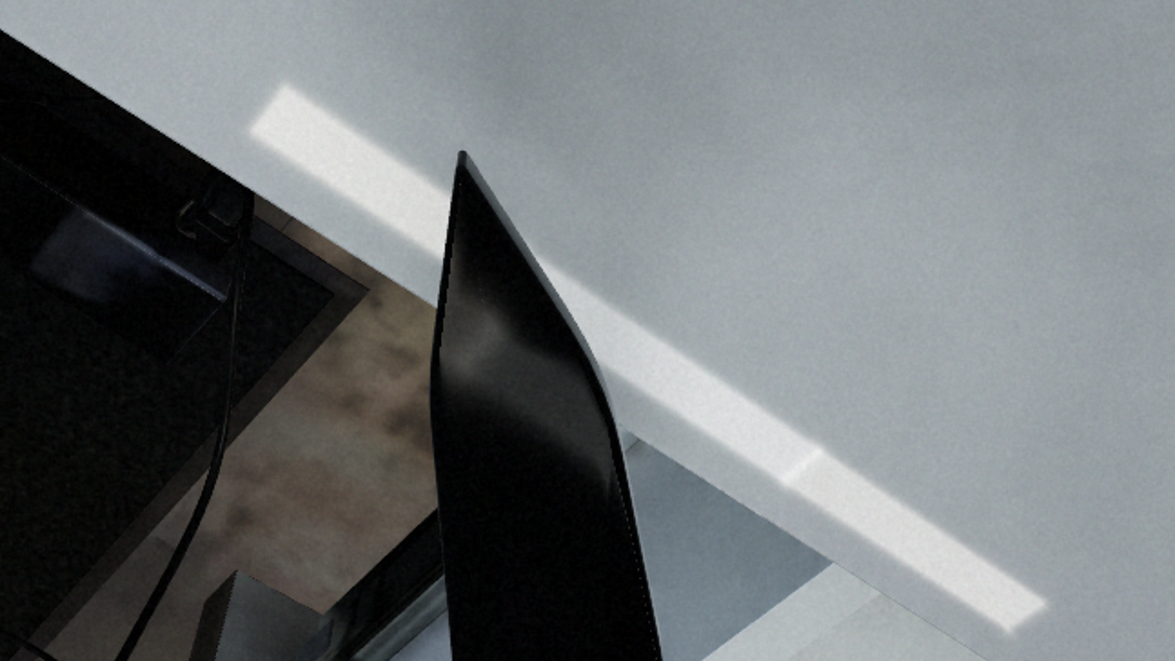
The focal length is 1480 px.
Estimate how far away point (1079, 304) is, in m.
0.151
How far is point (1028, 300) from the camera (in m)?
0.150
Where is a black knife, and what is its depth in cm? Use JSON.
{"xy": [507, 409], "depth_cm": 8.6}
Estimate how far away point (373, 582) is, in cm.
41.3
